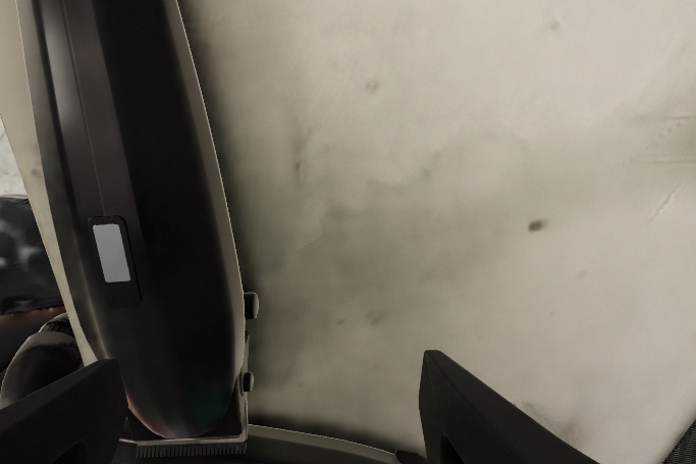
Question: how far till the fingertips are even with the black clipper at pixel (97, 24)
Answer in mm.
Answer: roughly 39 millimeters

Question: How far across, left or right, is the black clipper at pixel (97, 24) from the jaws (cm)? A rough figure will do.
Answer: 4 centimeters to the left

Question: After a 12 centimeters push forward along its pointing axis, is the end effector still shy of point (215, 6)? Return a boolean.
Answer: false

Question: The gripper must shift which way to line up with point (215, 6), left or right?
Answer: left

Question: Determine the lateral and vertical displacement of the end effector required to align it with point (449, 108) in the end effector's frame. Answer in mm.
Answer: 53 millimeters to the right, 44 millimeters up

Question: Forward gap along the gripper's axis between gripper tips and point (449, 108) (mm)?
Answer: roughly 76 millimeters

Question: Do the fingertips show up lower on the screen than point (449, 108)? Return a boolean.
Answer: true

